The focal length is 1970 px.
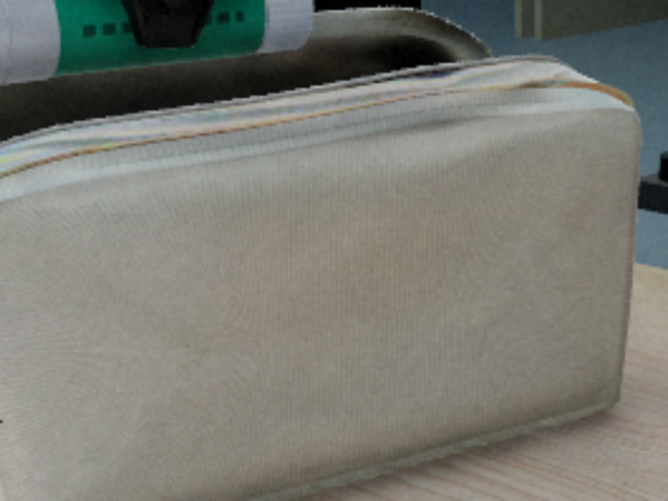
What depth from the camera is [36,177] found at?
0.441 metres

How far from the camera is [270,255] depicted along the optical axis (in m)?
0.477

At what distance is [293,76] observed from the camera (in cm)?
55.9

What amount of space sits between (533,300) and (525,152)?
44mm

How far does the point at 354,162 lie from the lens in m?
0.480

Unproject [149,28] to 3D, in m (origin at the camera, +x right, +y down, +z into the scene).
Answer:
(-0.044, -0.053, 0.473)

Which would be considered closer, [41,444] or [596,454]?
[41,444]

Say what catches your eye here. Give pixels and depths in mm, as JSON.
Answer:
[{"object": "white pencil case", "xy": [220, 225], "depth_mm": 467}]

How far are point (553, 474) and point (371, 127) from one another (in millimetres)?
110

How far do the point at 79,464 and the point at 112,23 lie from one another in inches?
4.10

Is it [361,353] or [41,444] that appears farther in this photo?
[361,353]

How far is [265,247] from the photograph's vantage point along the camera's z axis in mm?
475

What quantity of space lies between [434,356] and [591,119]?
75mm

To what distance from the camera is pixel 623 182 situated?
53.9cm

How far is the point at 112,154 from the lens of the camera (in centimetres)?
44.8

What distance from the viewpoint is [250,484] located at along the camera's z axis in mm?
497

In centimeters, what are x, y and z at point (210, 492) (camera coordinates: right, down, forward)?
(-3.0, 6.0, 49.1)
